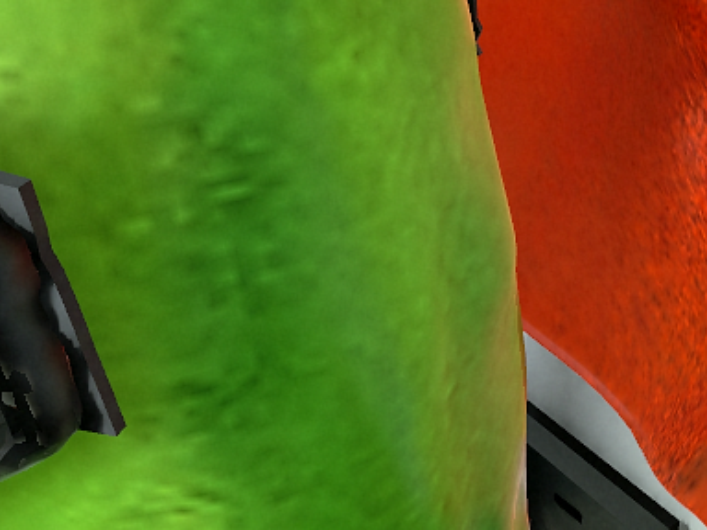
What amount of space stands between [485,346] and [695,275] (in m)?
0.193

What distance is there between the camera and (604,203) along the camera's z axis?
0.269 metres

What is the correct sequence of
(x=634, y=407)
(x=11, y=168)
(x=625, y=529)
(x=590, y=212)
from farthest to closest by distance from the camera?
1. (x=625, y=529)
2. (x=590, y=212)
3. (x=634, y=407)
4. (x=11, y=168)

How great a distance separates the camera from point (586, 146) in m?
0.276

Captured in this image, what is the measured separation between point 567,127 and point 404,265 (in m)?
0.225

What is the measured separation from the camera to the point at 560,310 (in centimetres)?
25.6

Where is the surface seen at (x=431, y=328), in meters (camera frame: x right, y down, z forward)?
(0.005, 0.004, 0.065)

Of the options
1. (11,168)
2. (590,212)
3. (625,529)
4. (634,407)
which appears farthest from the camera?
(625,529)

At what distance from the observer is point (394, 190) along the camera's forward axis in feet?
0.198

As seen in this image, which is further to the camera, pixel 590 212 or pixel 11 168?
pixel 590 212

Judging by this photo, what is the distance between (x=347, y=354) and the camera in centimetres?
6.1

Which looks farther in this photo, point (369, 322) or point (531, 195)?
point (531, 195)

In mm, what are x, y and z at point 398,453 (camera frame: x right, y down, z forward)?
(3, 11, 66)

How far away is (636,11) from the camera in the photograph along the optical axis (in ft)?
0.929

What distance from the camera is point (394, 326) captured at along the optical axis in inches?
2.47

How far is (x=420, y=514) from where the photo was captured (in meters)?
0.070

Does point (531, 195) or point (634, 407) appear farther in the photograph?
point (531, 195)

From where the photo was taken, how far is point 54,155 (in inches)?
2.05

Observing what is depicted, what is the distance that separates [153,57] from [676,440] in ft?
0.666

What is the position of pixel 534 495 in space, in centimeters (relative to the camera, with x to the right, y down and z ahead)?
(6.7, 8.6, 40.5)
